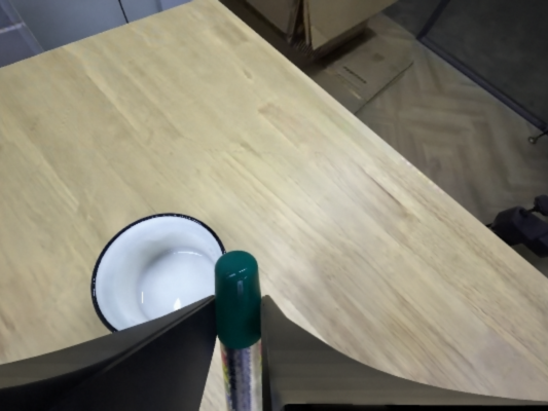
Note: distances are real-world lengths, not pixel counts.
Give me the direct distance from pixel (x=395, y=174) to pixel (x=95, y=206). Around 0.387 metres
Is pixel (x=390, y=316) farther from the camera than pixel (x=395, y=174)? (yes/no) No
Next, the distance between pixel (x=321, y=379) and pixel (x=390, y=316). Around 0.311 metres
